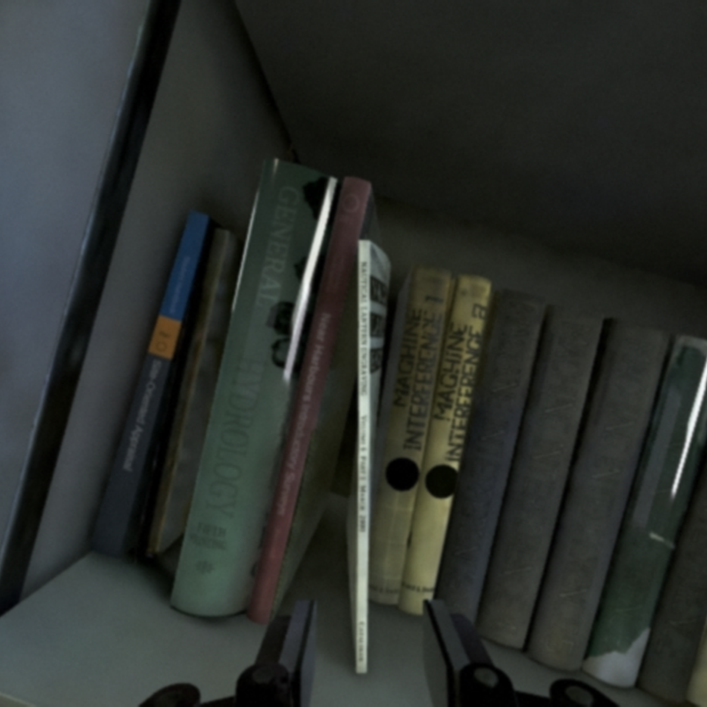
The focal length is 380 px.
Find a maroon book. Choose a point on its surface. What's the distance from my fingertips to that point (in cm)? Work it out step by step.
Where the fingertips would meet: at (369, 627), depth ≈ 13.0 cm
Maroon book: at (332, 360), depth ≈ 24.0 cm
Ahead = object depth - fingertip depth = 24.0 - 13.0 = 11.0 cm
Right of the fingertips ≈ -2.0 cm
Down from the fingertips ≈ -8.9 cm
Total distance = √(ahead² + right² + down²) = √(11.0² + (-2.0)² + (-8.9)²) = 14.3 cm
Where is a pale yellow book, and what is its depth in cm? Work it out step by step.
Location: (435, 480)
Edge pixels: (416, 615), (472, 275)
Apparent size = √((472 - 416)² + (615 - 275)²) = 345 px
Real size ≈ 25.4 cm
Depth = focal length × real size / apparent size = 380 × 25.4 / 345 = 28.0 cm
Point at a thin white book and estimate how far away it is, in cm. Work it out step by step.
Location: (371, 304)
Edge pixels: (355, 665), (375, 244)
Apparent size = √((375 - 355)² + (665 - 244)²) = 421 px
Real size ≈ 24.6 cm
Depth = focal length × real size / apparent size = 380 × 24.6 / 421 = 22.2 cm
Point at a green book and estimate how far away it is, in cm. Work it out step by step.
Location: (280, 227)
Edge pixels: (204, 619), (304, 166)
Apparent size = √((304 - 204)² + (619 - 166)²) = 464 px
Real size ≈ 26.7 cm
Depth = focal length × real size / apparent size = 380 × 26.7 / 464 = 21.9 cm
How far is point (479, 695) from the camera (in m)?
0.082
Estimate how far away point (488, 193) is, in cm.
36.7
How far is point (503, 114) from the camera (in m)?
0.255
